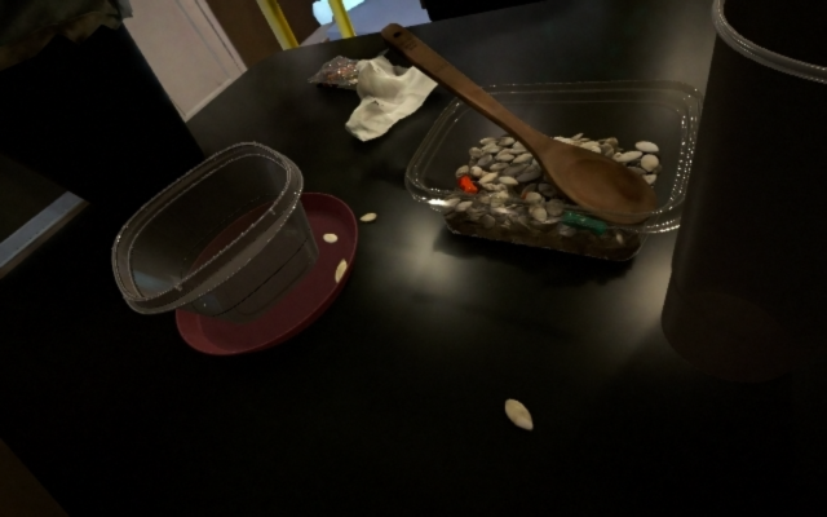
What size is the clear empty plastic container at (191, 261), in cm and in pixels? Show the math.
Physical span ≈ 14.5 cm
Edges: (135, 310), (303, 184)
Span in the image = √((303 − 135)² + (310 − 184)²) = 210 px
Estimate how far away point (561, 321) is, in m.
0.237
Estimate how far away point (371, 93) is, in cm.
47.3
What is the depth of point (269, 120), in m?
0.599
